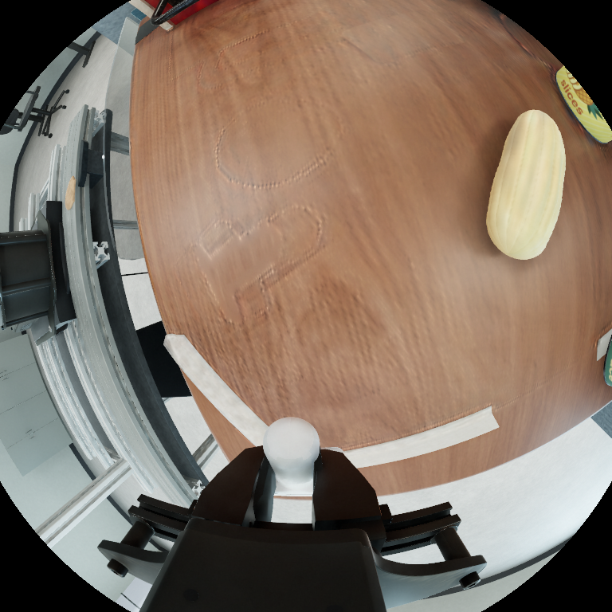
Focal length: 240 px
Depth ordering question: point [355, 398] in front of the pale yellow ribbed vegetable at [527, 217] relative to the camera? Reply YES or NO.
NO
What distance separates point [456, 96] from the camera (inches)? Roughly is fine.
About 3 in from the camera.
what is distance of point [158, 244] to the camera
[inches] Roughly is fine.
Somewhere near 5 in.
Which has the lower depth value, point [184, 354] or point [375, 162]?
It looks like point [375, 162] is nearer.
Range to point [203, 467] (inches)? Roughly is fine.
11 in, roughly.
In this image, is point [518, 190] over 1.2 in away from the camera? Reply YES or NO.
YES
